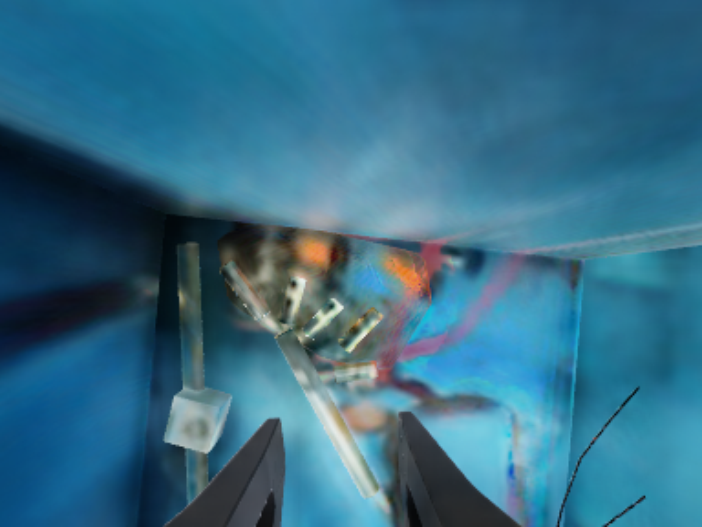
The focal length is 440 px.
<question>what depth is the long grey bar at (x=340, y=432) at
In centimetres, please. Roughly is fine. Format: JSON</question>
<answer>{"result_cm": 11}</answer>
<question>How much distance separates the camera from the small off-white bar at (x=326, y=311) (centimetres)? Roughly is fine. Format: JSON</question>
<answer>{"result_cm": 11}</answer>
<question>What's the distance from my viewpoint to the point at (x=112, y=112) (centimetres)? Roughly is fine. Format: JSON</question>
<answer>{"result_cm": 5}</answer>
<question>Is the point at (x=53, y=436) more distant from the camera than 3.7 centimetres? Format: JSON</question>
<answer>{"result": true}</answer>
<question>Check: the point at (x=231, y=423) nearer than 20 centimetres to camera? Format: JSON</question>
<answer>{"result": true}</answer>
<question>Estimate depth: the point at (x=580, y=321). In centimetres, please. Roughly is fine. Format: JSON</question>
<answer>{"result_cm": 11}</answer>
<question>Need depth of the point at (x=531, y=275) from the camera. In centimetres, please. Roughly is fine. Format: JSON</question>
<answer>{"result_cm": 11}</answer>
